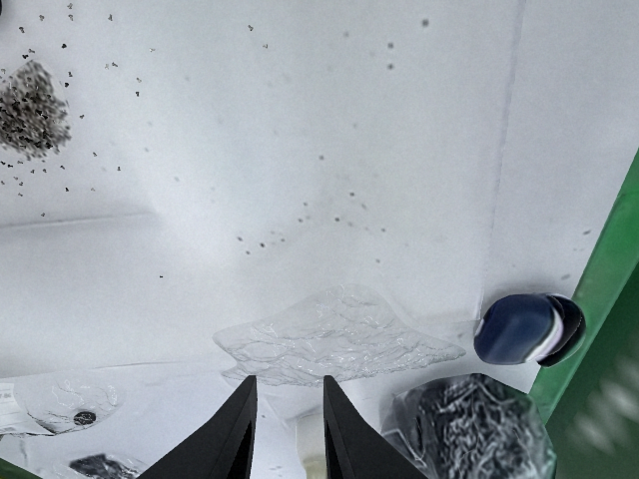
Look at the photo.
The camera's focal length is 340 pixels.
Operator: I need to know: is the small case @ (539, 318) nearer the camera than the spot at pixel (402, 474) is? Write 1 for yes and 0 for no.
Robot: 0
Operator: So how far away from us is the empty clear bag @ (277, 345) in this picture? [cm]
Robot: Estimated at 20.0 centimeters.
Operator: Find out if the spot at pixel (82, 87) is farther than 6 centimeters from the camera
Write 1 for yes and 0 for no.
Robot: 1
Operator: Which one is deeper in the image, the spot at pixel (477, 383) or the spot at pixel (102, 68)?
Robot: It's the spot at pixel (477, 383).
